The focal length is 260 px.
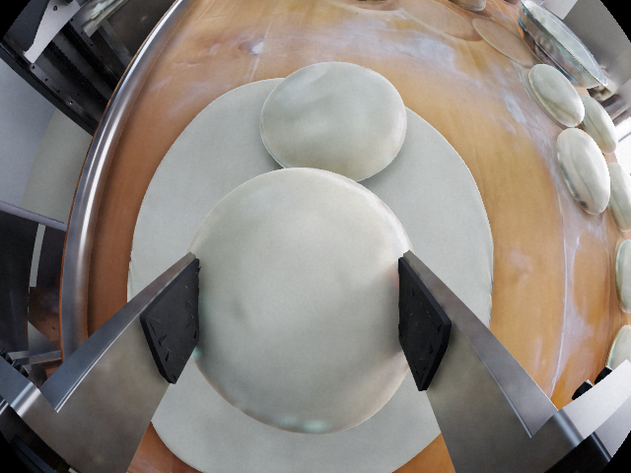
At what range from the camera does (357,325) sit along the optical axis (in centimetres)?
7.2

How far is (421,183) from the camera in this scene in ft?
0.55

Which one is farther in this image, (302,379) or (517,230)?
(517,230)

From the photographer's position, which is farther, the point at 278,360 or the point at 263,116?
the point at 263,116

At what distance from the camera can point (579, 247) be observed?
164mm

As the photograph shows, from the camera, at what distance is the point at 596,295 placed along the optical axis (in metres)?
0.15

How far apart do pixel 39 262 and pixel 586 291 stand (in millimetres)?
1919

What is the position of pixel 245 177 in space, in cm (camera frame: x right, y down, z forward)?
(-4.9, -4.1, 16.9)

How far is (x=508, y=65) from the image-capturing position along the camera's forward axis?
0.687ft

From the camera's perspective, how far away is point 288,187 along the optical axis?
0.08 m

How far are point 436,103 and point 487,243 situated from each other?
12.9 cm

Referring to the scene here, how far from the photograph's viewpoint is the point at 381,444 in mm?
132

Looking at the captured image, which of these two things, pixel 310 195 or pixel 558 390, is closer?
pixel 310 195

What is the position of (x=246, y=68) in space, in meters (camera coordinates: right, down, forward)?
(-0.064, -0.156, 0.196)

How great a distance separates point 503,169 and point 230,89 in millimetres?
251

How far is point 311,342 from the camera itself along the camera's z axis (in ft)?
0.23

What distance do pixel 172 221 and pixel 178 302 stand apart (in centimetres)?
12.3
